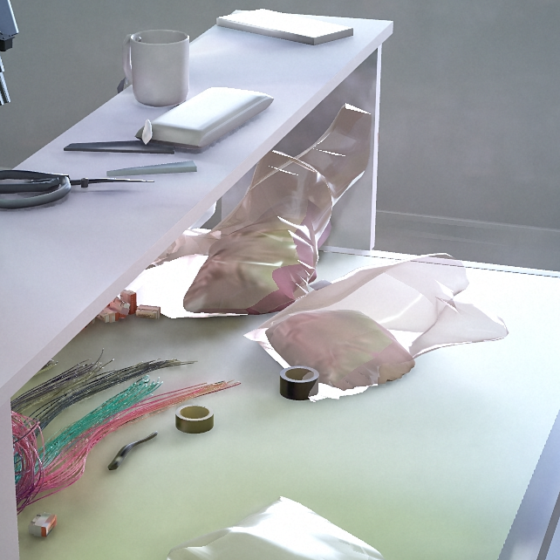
(1) I need the actual distance from the spot at pixel column 109, row 344 to the spot at pixel column 144, row 528, not the on-screen one.
1. 0.5 meters
2. 1.7 meters
3. 0.3 meters
4. 0.9 meters
Solution: 1
(2) I need the actual distance from the small tape roll near column 187, row 416 to the scissors near column 52, row 182, not the on-screen one.
1. 0.2 meters
2. 0.4 meters
Solution: 2
(3) I need the actual distance from the spot at pixel column 554, row 286 to the spot at pixel column 246, row 463, not the on-screen one.
1. 1.5 meters
2. 0.7 meters
3. 0.3 meters
Solution: 2
(4) I need the actual distance from the spot at pixel column 381, row 511 to the spot at pixel column 175, row 456, not the on-screen one. No need to be exact.
Solution: 0.3 meters
(5) Estimate the distance from the camera to the small tape roll near column 187, row 416.
1. 1.3 meters
2. 2.4 meters
Solution: 2
